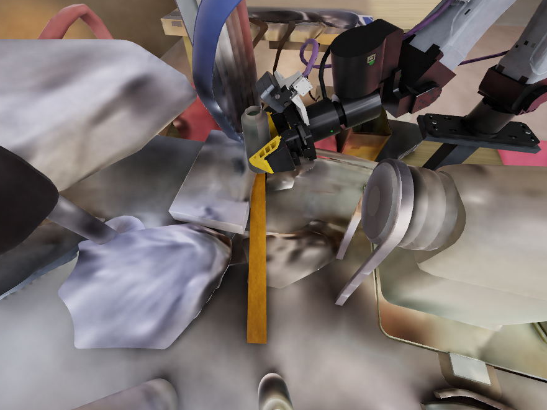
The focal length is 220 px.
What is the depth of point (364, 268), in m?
0.22
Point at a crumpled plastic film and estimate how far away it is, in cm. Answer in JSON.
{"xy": [191, 261], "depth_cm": 29.3}
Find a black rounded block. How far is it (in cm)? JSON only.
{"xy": [5, 211], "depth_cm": 18.0}
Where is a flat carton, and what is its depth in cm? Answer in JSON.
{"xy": [224, 196], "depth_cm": 37.1}
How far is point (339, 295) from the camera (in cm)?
28.0
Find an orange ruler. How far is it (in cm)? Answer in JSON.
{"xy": [259, 333], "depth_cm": 27.8}
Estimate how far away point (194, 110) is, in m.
0.80
